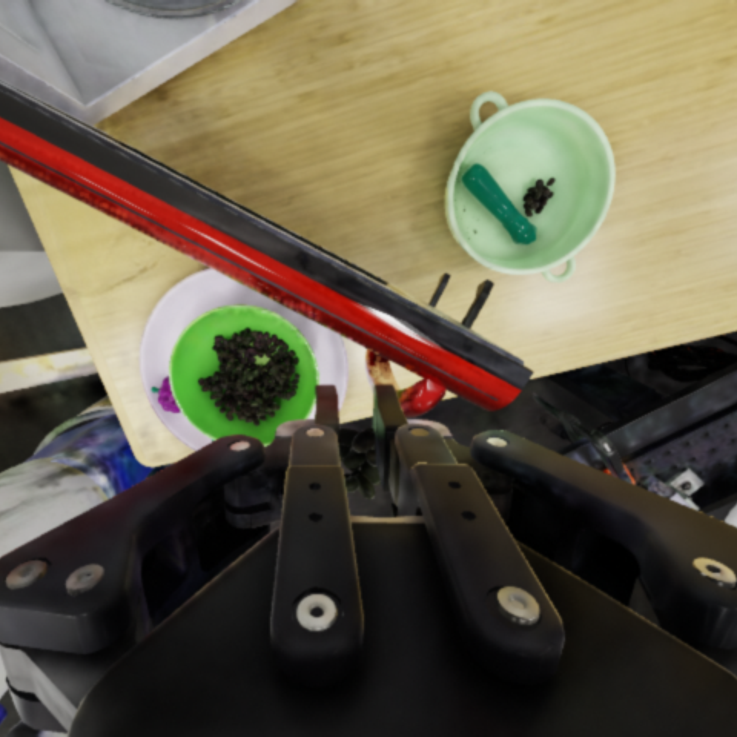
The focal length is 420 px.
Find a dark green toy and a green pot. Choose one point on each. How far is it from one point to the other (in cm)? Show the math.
Dark green toy: at (482, 180), depth ≈ 41.9 cm
Green pot: at (524, 160), depth ≈ 43.7 cm
Difference in the image plane ≈ 5.8 cm
Depth difference = 43.7 - 41.9 = 1.8 cm
Total distance = √(difference in the image plane² + depth difference²) = √(5.8² + 1.8²) = 6.1 cm
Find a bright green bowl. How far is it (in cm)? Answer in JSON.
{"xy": [186, 352], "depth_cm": 45.4}
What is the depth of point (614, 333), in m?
0.490
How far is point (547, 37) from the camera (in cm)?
40.8
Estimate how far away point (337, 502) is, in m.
0.074
